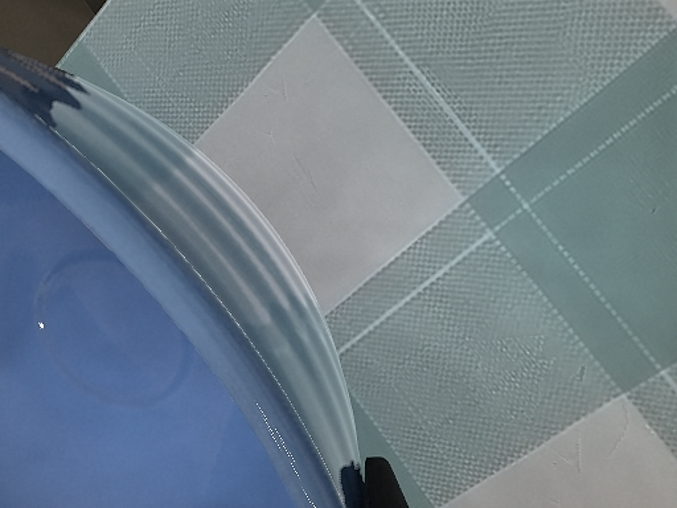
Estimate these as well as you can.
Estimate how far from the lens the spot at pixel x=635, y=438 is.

About 8.0 in

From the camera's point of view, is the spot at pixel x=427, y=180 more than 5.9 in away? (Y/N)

Y

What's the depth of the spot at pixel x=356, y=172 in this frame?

About 8.7 in

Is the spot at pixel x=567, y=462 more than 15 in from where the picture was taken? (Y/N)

N

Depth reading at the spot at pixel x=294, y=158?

About 9.0 in

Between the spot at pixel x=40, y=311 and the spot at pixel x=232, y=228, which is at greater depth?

The spot at pixel x=40, y=311

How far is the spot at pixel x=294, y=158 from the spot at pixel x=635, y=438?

About 5.5 in

